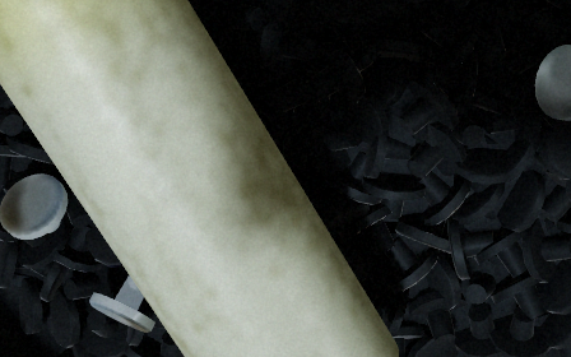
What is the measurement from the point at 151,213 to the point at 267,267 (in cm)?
2.5

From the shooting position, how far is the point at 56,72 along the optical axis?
0.205 meters

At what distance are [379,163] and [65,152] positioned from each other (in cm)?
7.3

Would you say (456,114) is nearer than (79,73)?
No

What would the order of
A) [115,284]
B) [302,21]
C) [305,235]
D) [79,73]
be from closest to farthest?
[79,73]
[305,235]
[302,21]
[115,284]

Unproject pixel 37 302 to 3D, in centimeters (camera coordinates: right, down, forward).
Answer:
(-6.0, 3.0, 27.6)

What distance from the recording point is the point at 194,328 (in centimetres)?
22.4

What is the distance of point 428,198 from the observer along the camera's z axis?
25.8 cm

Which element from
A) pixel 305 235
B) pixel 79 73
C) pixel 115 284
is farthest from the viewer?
pixel 115 284

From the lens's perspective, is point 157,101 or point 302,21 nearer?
point 157,101

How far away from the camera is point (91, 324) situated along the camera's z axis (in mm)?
273

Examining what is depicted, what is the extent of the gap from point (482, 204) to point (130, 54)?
0.092 metres

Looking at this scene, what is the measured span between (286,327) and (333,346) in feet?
0.037

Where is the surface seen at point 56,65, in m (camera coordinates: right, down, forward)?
(-0.042, -0.021, 0.205)

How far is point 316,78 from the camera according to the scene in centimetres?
24.5

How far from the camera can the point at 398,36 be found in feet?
0.797

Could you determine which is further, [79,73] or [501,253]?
[501,253]

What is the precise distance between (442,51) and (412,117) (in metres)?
0.016

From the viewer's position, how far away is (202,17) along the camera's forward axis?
0.803 ft

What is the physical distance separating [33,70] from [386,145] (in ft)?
0.269

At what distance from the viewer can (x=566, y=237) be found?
255 mm

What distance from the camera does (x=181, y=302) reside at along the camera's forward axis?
0.726 ft

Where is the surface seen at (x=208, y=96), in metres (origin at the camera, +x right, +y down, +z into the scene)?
(-0.015, -0.016, 0.214)
